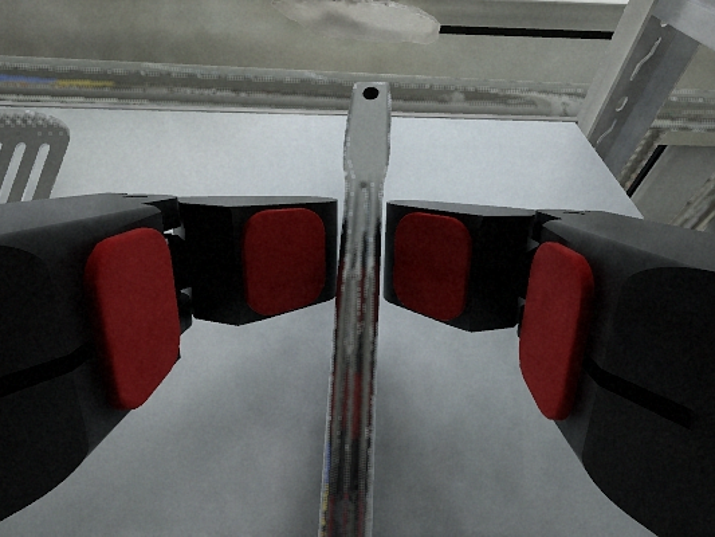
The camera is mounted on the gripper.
From this vantage point, how far off is the spot at pixel 87,508 in cm? Just the number.
12.1
Which is nearer in depth, the spot at pixel 314,449 or the slotted turner near 42,128?
spot at pixel 314,449
Where along the depth axis is the spot at pixel 207,137, counting from the camera in cm? Just the number.
26.9
What is the direct line distance between the spot at pixel 519,436 and the spot at pixel 207,137 in cm? Just the number.
27.3
The spot at pixel 519,436 — depth in cm? Just the number.
12.8
distance from camera to the spot at pixel 432,230 in cm? Just the number.
11.2
Is the camera more than 30 centimeters away from the spot at pixel 277,267?
No.
Compute the norm of the vector from the slotted turner near 42,128 to the spot at pixel 314,449. [cm] Just the number.
23.2
